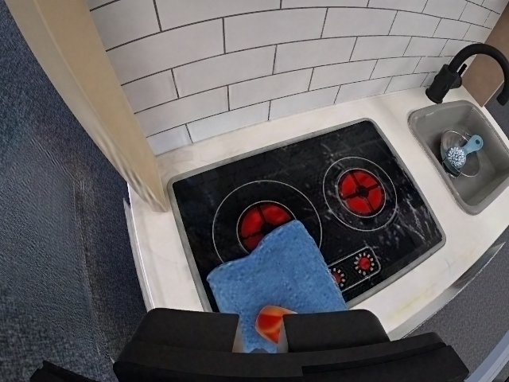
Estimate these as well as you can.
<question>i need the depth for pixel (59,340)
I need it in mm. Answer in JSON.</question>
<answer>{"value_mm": 205}</answer>
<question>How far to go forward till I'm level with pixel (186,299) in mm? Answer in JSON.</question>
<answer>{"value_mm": 80}</answer>
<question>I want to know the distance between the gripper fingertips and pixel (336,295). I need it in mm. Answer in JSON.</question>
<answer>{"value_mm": 104}</answer>
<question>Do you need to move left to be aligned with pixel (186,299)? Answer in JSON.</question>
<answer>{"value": true}</answer>
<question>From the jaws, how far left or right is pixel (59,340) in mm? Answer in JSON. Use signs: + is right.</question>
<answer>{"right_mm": -232}</answer>
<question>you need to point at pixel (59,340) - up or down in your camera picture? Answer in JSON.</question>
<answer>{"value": "down"}</answer>
